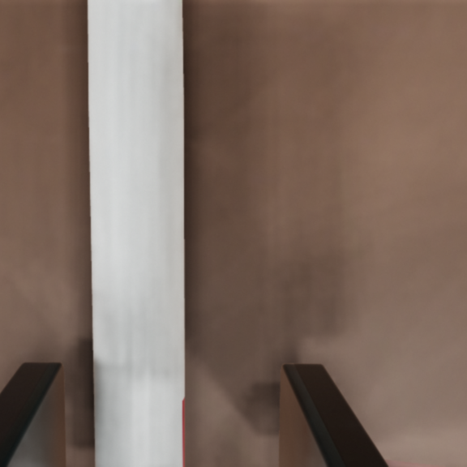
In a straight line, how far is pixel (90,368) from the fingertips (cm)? 1.8 cm
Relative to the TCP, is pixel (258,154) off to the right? yes
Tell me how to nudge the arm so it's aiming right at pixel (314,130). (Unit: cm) right 2.5 cm; up 5.0 cm
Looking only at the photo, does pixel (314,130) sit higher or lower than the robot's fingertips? higher
